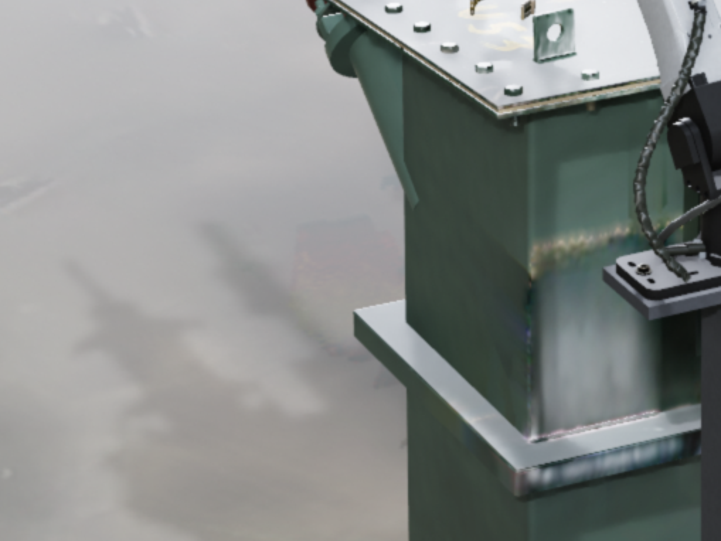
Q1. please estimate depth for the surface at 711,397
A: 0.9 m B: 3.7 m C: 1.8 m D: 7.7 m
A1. B

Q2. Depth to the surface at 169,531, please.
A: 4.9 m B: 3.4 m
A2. A

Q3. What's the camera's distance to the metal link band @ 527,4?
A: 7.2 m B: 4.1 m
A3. B

